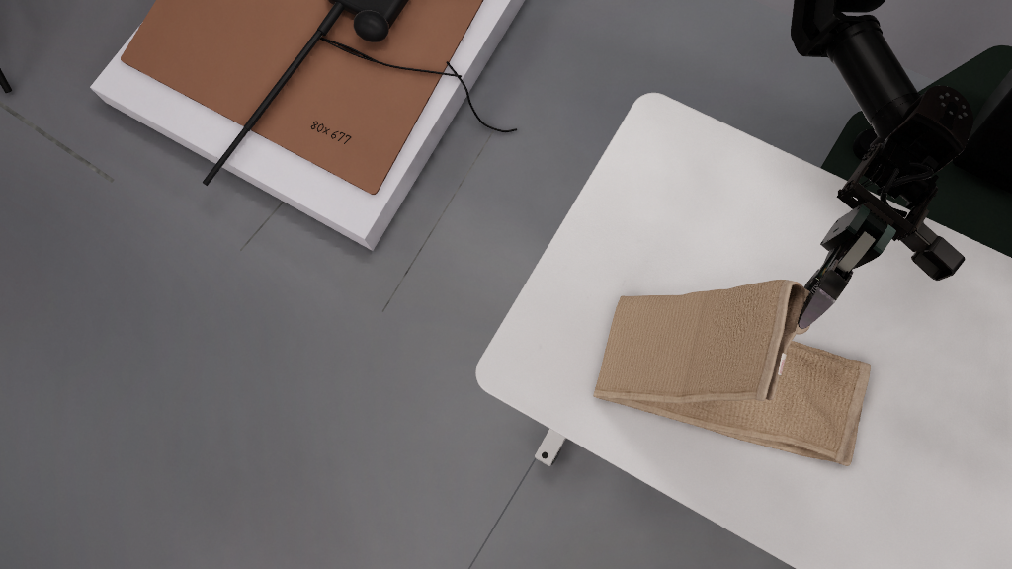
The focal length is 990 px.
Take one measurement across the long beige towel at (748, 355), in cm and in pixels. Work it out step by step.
Real span ≈ 39.7 cm
Edges: (612, 321), (866, 386)
Span in pixels = sqrt((866 - 612)^2 + (386 - 321)^2) = 262 px
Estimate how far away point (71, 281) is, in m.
2.573
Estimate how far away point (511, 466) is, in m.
2.335
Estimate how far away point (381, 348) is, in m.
2.445
